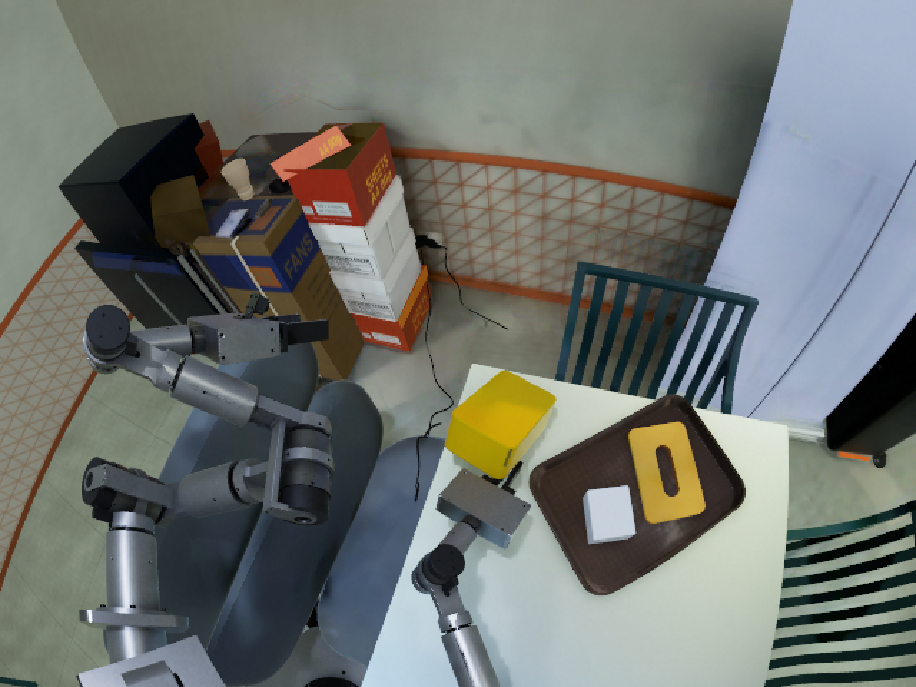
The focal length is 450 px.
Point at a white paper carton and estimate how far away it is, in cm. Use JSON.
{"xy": [388, 218], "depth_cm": 150.9}
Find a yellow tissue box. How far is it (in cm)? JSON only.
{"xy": [511, 414], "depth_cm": 82.6}
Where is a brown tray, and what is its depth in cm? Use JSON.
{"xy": [548, 481], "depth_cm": 87.4}
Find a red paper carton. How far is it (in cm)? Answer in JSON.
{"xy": [361, 188], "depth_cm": 128.7}
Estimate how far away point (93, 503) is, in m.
0.45
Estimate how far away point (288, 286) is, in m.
1.39
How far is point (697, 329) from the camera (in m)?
1.12
